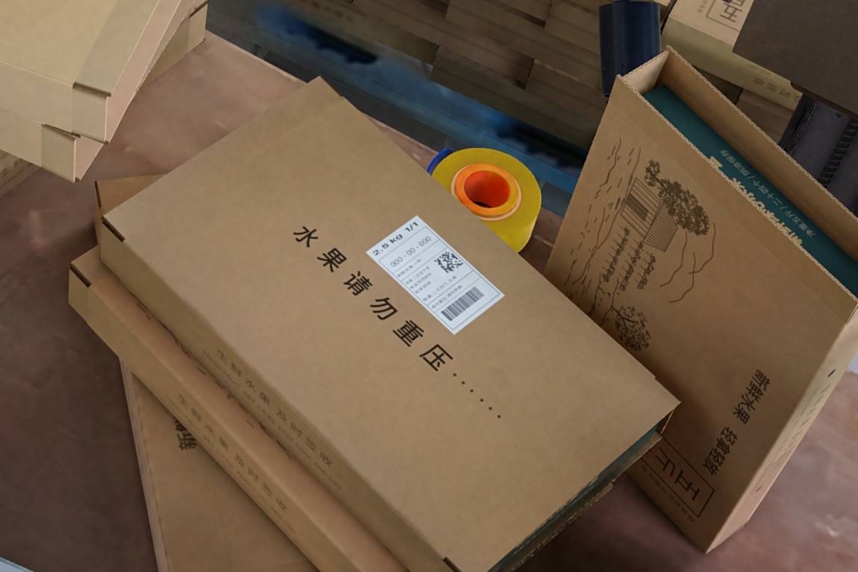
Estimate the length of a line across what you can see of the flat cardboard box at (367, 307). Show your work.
True size: about 54.6 cm
Edge pixels: (208, 148), (574, 514)
Size in pixels = sqrt((574 - 208)^2 + (514 - 148)^2) = 518 px
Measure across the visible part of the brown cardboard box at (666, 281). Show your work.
True size: about 32.7 cm
Edge pixels: (572, 194), (815, 417)
Size in pixels = sqrt((815 - 572)^2 + (417 - 194)^2) = 330 px
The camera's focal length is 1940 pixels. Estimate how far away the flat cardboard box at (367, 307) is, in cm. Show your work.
Distance from the camera = focal length * true size / size in pixels = 1940 * 54.6 / 518 = 204.5 cm
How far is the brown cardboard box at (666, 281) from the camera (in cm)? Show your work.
Distance from the camera = focal length * true size / size in pixels = 1940 * 32.7 / 330 = 192.2 cm
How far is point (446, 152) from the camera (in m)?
2.317
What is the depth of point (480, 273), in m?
2.010
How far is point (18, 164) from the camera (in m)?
2.235
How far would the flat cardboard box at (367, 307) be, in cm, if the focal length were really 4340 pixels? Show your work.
Distance from the camera = focal length * true size / size in pixels = 4340 * 54.6 / 518 = 457.5 cm
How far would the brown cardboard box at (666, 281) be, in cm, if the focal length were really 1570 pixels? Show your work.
Distance from the camera = focal length * true size / size in pixels = 1570 * 32.7 / 330 = 155.6 cm
